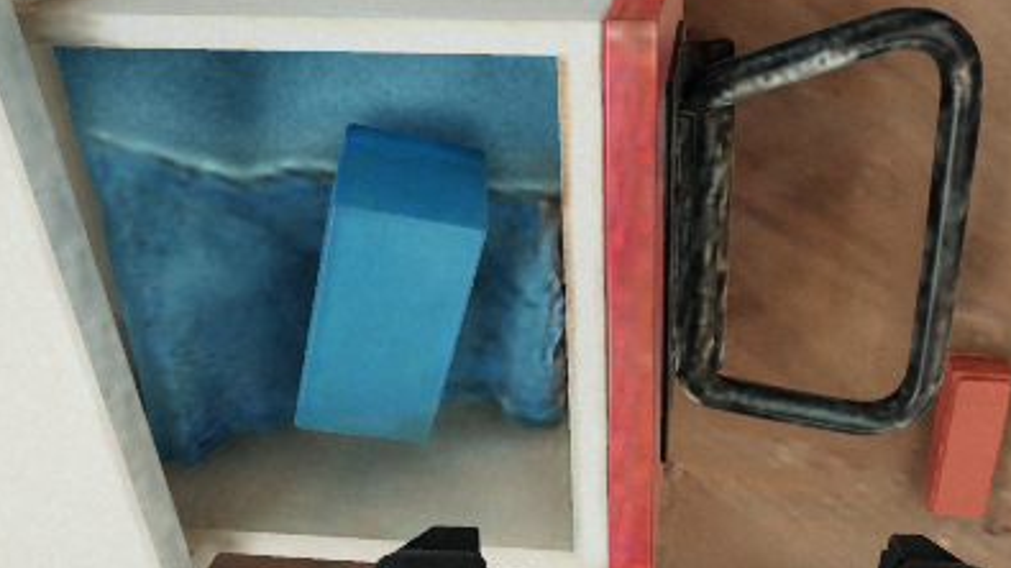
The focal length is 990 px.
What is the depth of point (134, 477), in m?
0.180
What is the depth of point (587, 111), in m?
0.157
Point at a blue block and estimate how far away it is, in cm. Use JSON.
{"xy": [428, 223], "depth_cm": 18.0}
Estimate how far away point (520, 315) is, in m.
0.223
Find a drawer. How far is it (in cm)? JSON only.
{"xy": [620, 213], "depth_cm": 16.6}
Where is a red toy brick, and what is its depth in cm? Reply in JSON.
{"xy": [971, 377], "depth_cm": 25.9}
